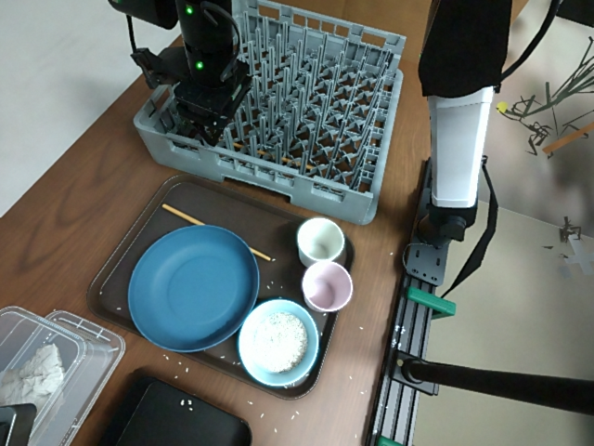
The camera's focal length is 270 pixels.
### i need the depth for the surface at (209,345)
16.0 inches

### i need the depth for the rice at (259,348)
17.6 inches

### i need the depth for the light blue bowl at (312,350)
16.8 inches

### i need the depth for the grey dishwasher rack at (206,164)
21.3 inches

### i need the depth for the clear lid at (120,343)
17.3 inches

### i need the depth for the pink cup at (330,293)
19.5 inches

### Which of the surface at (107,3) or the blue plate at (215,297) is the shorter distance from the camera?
The blue plate at (215,297)

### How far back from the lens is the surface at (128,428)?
15.6 inches

